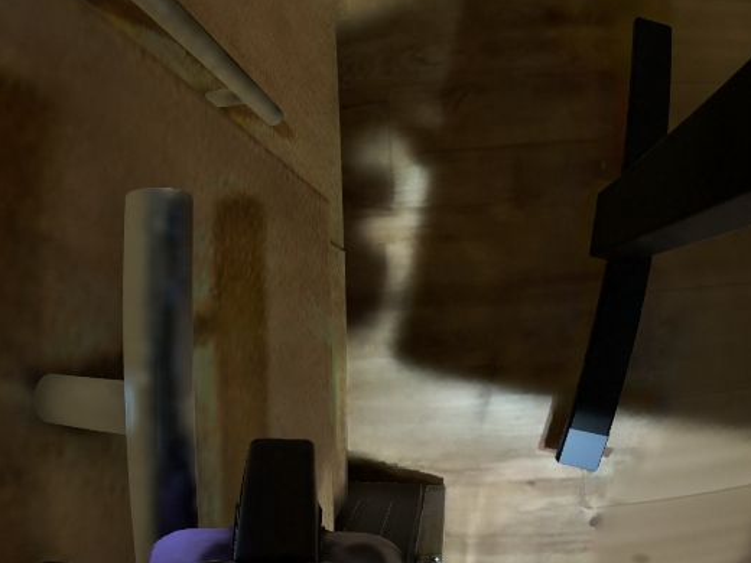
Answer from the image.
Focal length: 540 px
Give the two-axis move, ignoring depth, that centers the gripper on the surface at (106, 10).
Needs 7.4 centimetres left and 12.6 centimetres up to point at the surface at (106, 10).
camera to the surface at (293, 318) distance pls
That's 25.0 centimetres.
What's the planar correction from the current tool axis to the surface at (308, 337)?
The sideways and vertical offset from the gripper's axis to the surface at (308, 337) is 0.9 centimetres right and 2.5 centimetres down.
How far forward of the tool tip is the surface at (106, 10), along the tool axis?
Roughly 11.3 centimetres ahead of the tips.
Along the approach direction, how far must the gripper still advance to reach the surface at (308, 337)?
Around 17.1 centimetres forward.
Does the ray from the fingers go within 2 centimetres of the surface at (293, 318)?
Yes.
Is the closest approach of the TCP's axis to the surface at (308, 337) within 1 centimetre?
No.
